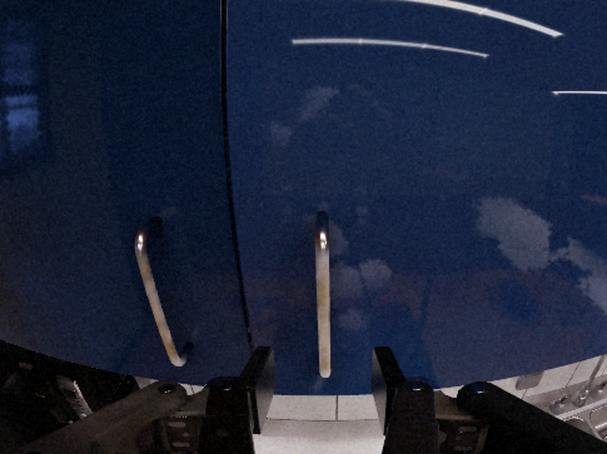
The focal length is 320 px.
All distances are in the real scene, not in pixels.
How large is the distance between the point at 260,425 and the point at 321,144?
0.136 meters

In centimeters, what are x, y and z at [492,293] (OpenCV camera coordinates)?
(13.2, 4.5, 18.9)

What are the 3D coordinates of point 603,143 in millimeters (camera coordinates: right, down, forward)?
(208, -64, 143)

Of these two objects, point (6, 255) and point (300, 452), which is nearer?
point (6, 255)

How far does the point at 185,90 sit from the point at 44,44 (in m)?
0.137

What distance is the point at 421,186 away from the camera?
0.169 m

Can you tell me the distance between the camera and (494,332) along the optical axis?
0.201m

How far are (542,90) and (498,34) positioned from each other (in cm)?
4.4

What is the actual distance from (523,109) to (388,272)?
0.436 ft

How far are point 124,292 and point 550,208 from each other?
1.024ft

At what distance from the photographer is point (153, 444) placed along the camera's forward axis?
7.4cm

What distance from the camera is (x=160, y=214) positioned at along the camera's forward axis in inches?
7.42

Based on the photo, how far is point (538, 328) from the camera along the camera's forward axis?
0.198m

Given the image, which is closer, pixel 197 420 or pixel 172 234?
pixel 197 420

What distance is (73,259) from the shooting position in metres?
0.207

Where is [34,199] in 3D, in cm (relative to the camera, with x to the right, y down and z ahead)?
(-21.9, -2.6, 19.1)

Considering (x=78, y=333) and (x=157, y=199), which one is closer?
(x=157, y=199)

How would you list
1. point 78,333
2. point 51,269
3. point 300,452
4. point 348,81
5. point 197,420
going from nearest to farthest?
point 197,420, point 348,81, point 51,269, point 78,333, point 300,452

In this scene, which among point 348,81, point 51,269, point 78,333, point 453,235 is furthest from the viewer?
point 78,333

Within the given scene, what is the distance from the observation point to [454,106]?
15.1cm

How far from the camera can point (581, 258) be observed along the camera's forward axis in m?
0.174

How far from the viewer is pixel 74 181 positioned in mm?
184
